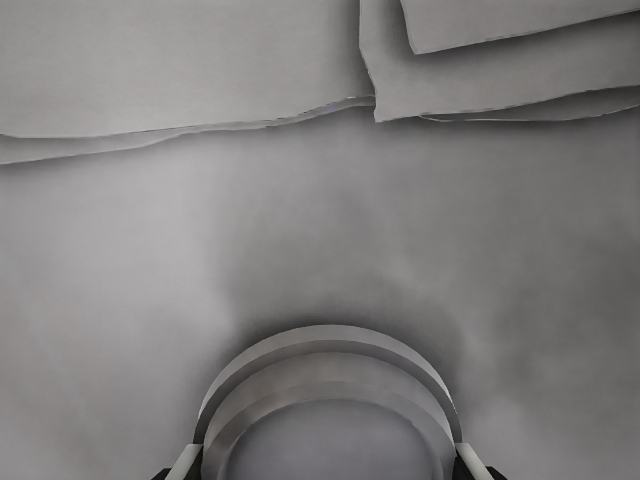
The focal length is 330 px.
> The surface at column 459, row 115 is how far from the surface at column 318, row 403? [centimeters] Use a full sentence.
Measured in 3D, the distance from the surface at column 318, row 403 to the surface at column 459, row 115 is 9.0 cm.
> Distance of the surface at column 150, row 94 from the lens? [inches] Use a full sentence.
Relative to the camera, the surface at column 150, row 94 sits at a depth of 3.5 in.
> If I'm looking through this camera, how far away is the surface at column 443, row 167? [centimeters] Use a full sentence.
Seen from the camera, the surface at column 443, row 167 lies at a depth of 10.0 cm.
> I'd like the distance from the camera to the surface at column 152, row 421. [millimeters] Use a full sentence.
The z-distance from the camera to the surface at column 152, row 421 is 121 mm.
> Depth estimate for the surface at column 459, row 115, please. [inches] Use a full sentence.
From the viewpoint of this photo, the surface at column 459, row 115 is 3.6 in away.
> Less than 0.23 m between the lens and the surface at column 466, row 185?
yes
